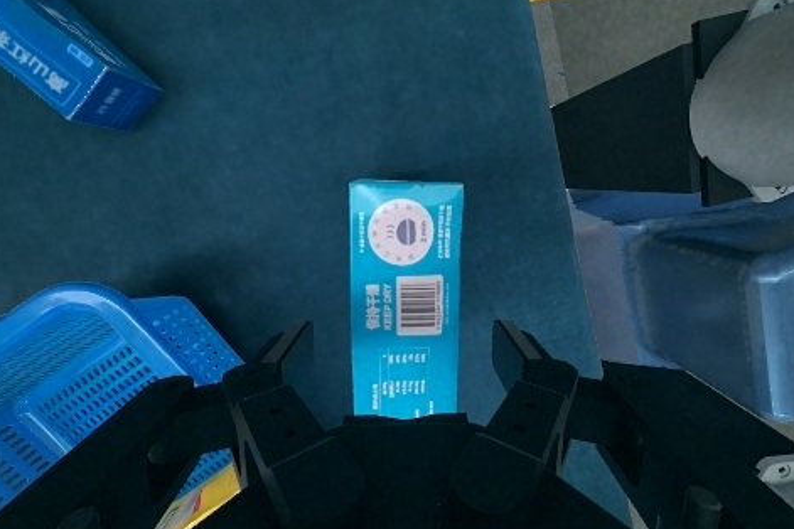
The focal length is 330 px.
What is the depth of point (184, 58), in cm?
27.5
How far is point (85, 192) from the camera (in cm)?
28.8
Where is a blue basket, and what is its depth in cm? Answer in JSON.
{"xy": [31, 376], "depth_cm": 28.0}
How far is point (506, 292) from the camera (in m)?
0.33
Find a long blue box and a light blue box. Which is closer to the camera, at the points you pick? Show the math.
Long blue box: at (5, 17), depth ≈ 21.6 cm
Light blue box: at (408, 300), depth ≈ 15.8 cm
Depths: 15.8 < 21.6
Closer to the camera: light blue box
